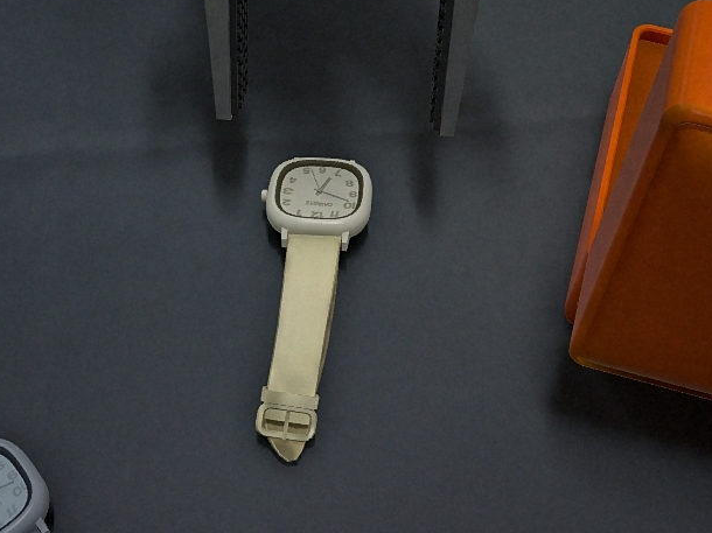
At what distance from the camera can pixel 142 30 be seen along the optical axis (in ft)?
1.386

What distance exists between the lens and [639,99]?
0.369m

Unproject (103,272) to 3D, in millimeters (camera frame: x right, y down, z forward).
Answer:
(-83, 2, 365)

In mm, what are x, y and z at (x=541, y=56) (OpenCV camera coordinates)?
(70, -80, 423)

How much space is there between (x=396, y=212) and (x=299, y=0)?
0.106 meters

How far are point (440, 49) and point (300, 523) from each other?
144 millimetres

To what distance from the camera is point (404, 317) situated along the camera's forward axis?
0.360 m

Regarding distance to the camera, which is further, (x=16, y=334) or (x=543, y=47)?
(x=543, y=47)

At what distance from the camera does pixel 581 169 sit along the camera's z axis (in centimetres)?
39.5

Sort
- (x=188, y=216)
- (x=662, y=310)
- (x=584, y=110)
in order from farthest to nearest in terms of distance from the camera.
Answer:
(x=584, y=110), (x=188, y=216), (x=662, y=310)

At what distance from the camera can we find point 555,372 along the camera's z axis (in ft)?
1.153

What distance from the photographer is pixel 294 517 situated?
0.323 metres

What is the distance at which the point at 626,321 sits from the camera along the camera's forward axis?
0.281 meters

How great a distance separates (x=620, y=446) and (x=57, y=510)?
0.168 metres

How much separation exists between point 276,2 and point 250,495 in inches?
7.88

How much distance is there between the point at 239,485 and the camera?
32.8cm

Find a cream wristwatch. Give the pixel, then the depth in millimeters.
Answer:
(318, 225), 355 millimeters

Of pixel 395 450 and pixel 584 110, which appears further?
pixel 584 110
